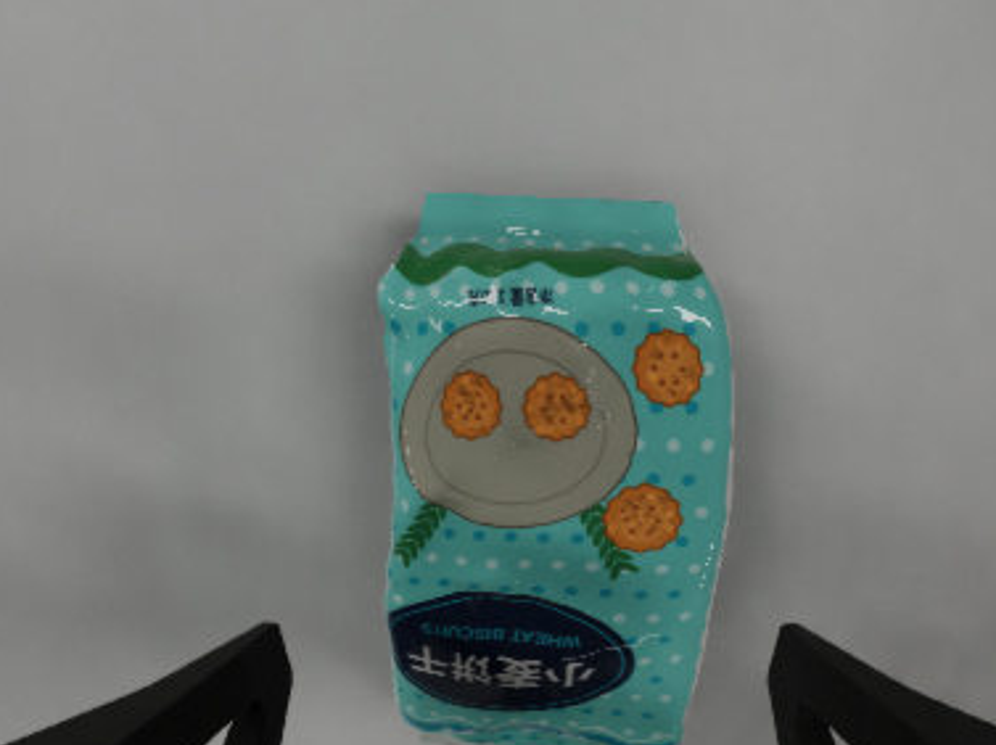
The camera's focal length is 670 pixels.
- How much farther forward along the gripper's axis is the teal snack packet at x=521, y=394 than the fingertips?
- 38 millimetres
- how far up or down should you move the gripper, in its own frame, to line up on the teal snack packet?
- up: 35 millimetres
